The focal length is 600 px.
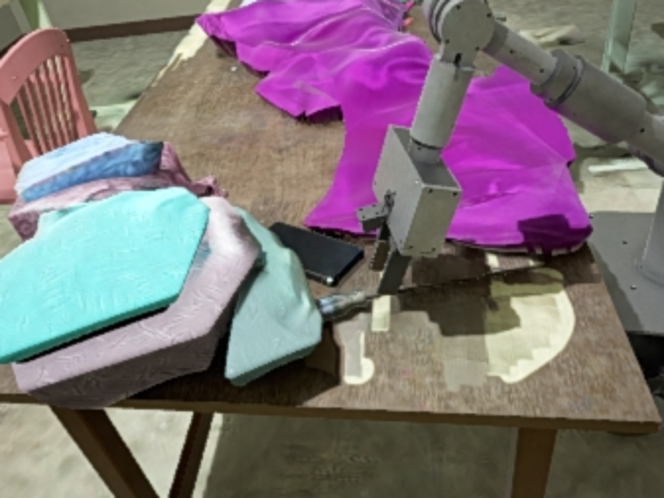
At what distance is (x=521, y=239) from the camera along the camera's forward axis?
0.778 meters

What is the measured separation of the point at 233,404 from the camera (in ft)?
2.154

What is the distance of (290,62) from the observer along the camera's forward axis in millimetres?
1341

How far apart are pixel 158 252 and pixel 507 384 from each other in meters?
0.400

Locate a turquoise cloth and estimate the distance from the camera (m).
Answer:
[111,245], 0.655 m

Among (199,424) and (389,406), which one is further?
(199,424)

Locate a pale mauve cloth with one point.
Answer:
(125, 351)

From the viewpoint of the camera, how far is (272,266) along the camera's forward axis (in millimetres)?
700

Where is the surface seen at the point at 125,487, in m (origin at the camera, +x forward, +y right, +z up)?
(0.982, -0.348, -0.403)

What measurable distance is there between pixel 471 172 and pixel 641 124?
0.998 ft

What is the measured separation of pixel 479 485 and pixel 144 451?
0.897 meters

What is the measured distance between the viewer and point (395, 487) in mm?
1406

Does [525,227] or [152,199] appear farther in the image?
[525,227]

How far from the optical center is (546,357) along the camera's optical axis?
645 mm

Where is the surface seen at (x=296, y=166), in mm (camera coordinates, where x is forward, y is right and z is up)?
(1077, -61, 143)

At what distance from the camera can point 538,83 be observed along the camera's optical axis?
2.122 ft

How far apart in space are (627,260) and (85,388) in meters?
1.365

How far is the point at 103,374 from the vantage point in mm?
603

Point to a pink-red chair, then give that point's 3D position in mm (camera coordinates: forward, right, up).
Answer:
[6,79], at (1742, -900, 462)

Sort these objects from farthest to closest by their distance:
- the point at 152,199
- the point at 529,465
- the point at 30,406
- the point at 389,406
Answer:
the point at 30,406 > the point at 529,465 > the point at 152,199 > the point at 389,406

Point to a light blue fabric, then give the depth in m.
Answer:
(83, 162), 0.796 m
